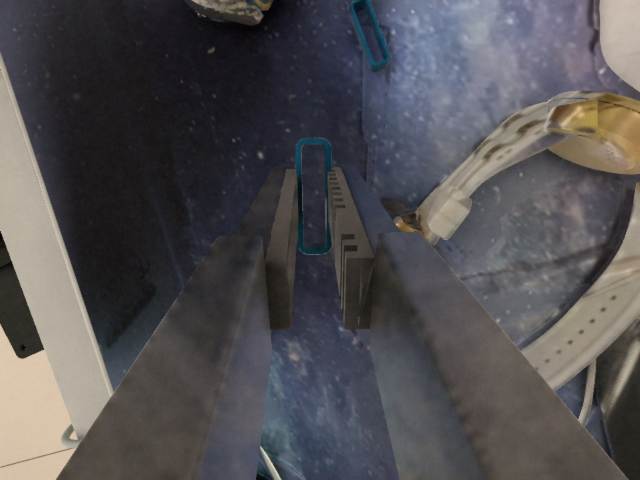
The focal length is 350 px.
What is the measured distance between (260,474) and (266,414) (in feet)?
0.105

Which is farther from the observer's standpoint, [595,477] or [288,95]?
[288,95]

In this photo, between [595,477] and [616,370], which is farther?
[616,370]

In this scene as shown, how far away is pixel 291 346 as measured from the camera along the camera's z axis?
0.183m

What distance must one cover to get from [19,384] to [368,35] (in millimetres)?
1334

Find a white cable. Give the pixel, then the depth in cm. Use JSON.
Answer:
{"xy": [592, 365], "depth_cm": 16.8}

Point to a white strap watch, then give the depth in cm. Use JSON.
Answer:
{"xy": [568, 119], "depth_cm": 12.3}

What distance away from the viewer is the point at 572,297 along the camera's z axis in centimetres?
17.4

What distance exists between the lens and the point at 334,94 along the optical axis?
0.560 feet

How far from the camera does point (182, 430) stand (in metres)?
0.020

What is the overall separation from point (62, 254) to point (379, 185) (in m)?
0.169

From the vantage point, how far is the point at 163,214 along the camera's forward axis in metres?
0.180

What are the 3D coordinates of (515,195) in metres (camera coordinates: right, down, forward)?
(0.095, -0.022, 0.171)

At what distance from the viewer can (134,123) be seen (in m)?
0.177

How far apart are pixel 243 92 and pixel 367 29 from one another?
67mm

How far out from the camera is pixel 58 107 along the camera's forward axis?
17.8 cm

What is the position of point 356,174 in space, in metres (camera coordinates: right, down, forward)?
(0.009, -0.016, 0.087)

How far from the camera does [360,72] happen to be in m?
0.169
